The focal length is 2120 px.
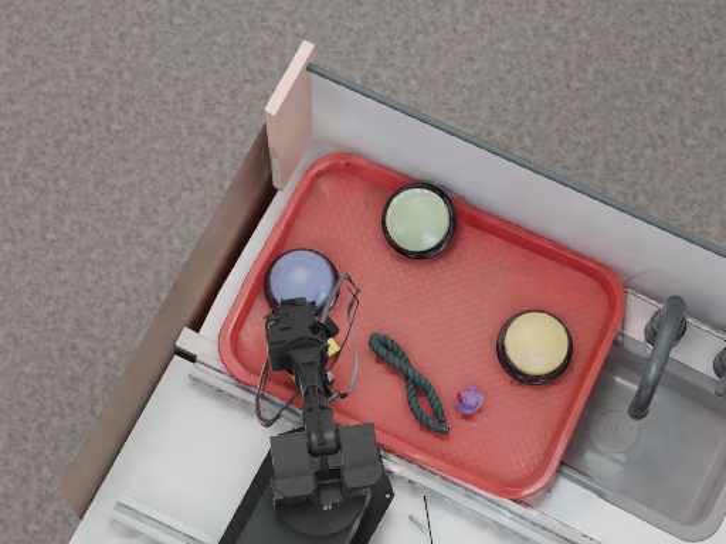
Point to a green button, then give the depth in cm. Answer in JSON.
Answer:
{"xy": [417, 234], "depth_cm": 243.6}

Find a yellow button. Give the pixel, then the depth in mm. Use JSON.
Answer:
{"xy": [532, 337], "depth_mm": 2411}

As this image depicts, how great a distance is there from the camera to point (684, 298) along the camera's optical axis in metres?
2.44

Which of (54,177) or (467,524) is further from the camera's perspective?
(54,177)

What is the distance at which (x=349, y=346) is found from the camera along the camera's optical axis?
8.028 feet

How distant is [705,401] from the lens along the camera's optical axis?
8.129 ft

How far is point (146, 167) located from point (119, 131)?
0.242 ft

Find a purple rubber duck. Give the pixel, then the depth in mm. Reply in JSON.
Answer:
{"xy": [475, 398], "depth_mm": 2400}

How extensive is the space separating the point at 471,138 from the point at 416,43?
3.683 ft

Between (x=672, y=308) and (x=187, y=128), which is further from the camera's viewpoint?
(x=187, y=128)

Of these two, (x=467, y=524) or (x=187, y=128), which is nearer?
(x=467, y=524)

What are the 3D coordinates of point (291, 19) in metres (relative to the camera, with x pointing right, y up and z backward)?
(-0.113, 0.399, -3.344)

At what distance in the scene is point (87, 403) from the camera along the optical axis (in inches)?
125.31

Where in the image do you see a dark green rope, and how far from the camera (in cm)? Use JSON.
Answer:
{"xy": [400, 363], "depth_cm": 242.1}

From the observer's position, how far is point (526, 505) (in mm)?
2412

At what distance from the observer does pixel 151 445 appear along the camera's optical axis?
2.44 meters

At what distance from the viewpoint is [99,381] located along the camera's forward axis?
319.1 centimetres

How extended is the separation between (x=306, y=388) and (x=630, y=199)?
1.30m

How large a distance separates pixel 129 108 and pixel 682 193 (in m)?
0.87

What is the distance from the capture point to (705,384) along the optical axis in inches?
96.30

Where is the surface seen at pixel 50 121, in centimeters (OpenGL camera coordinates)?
(-48.5, 23.4, -329.5)
